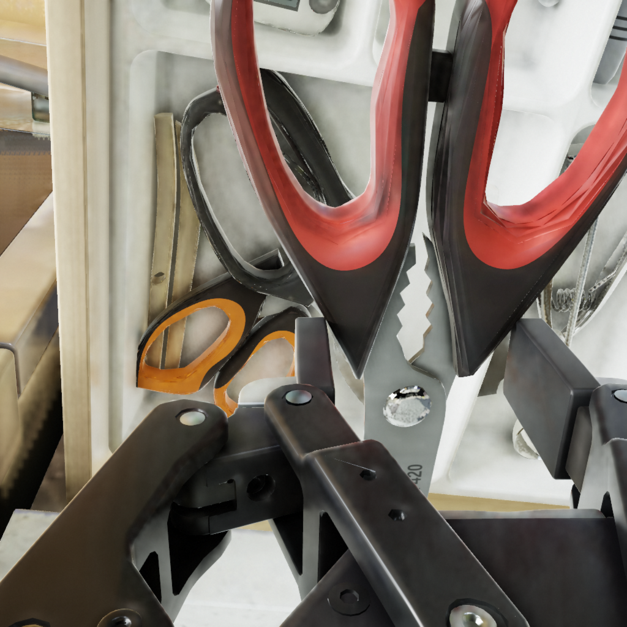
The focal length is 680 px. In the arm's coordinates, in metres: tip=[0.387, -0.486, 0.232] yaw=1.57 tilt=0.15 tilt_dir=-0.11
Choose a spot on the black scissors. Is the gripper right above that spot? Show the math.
Black scissors: pixel (211, 101)
Spot straight below the gripper: (356, 133)
Gap right in the image ~ -0.066 m
Gap up in the image ~ 0.022 m
Image right, in the arm's axes = (cos(yaw), sin(yaw)) = (cos(1.57), sin(1.57)) = (0.001, 1.000)
Image up, in the arm's axes = (-sin(yaw), cos(yaw)) = (-1.000, 0.001)
Move = gap right * image right + gap up * image up = -0.066 * (0.001, 1.000) + 0.022 * (-1.000, 0.001) = (-0.022, -0.066) m
New position = tip + move = (0.387, -0.486) + (-0.022, -0.066) = (0.365, -0.552) m
Distance to move = sqrt((-0.022)**2 + (-0.066)**2) = 0.070 m
Lined up (within 0.02 m)? 0.070 >= 0.02, so no
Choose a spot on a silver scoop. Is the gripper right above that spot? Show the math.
Silver scoop: pixel (604, 281)
Spot straight below the gripper: (356, 133)
Gap right in the image ~ 0.136 m
Gap up in the image ~ -0.075 m
Image right, in the arm's axes = (cos(yaw), sin(yaw)) = (cos(1.57), sin(1.57)) = (0.001, 1.000)
Image up, in the arm's axes = (-sin(yaw), cos(yaw)) = (-1.000, 0.001)
Move = gap right * image right + gap up * image up = 0.136 * (0.001, 1.000) + (-0.075) * (-1.000, 0.001) = (0.075, 0.136) m
New position = tip + move = (0.387, -0.486) + (0.075, 0.136) = (0.462, -0.350) m
Distance to move = sqrt(0.075**2 + 0.136**2) = 0.155 m
Lined up (within 0.02 m)? 0.155 >= 0.02, so no
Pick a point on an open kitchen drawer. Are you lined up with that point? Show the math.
Open kitchen drawer: pixel (81, 22)
Spot straight below the gripper: (356, 133)
Gap right in the image ~ -0.101 m
Gap up in the image ~ 0.060 m
Image right, in the arm's axes = (cos(yaw), sin(yaw)) = (cos(1.57), sin(1.57)) = (0.001, 1.000)
Image up, in the arm's axes = (-sin(yaw), cos(yaw)) = (-1.000, 0.001)
Move = gap right * image right + gap up * image up = -0.101 * (0.001, 1.000) + 0.060 * (-1.000, 0.001) = (-0.060, -0.101) m
New position = tip + move = (0.387, -0.486) + (-0.060, -0.101) = (0.327, -0.587) m
Distance to move = sqrt((-0.060)**2 + (-0.101)**2) = 0.117 m
Lined up (within 0.02 m)? 0.117 >= 0.02, so no
